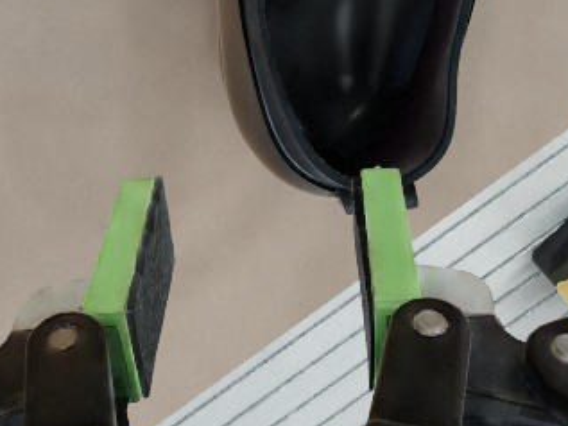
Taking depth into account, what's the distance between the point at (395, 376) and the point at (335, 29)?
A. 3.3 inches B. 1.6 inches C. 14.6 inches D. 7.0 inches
D. 7.0 inches
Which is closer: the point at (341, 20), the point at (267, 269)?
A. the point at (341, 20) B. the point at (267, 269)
A. the point at (341, 20)
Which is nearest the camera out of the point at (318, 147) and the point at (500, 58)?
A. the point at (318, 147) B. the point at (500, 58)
A. the point at (318, 147)
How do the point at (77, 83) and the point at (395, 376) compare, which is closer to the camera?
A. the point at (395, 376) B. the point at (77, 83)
A. the point at (395, 376)
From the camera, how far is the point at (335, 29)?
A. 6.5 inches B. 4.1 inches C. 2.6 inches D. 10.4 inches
D. 10.4 inches
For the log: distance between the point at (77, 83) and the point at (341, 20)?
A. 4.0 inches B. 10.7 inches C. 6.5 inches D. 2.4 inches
A. 4.0 inches
